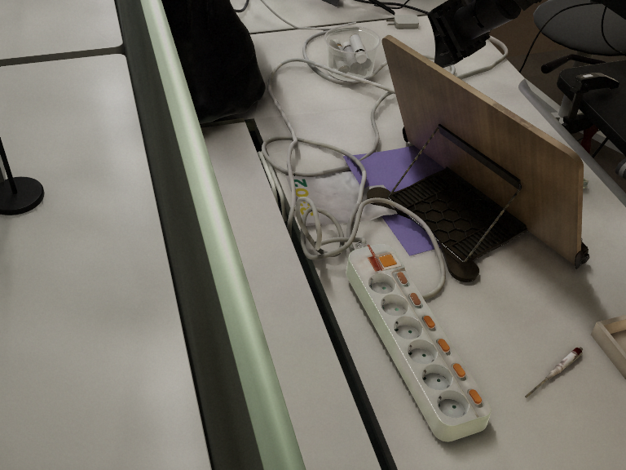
Find the depth of point x=43, y=264. Round it.
1.12 meters.

Quick one: how much further out is the white plug at x=403, y=24 than the voltage tester at x=561, y=366? Round it.
0.71 meters.

Between point x=81, y=166 and the white power strip at x=448, y=411, which is at greater depth?
Point x=81, y=166.

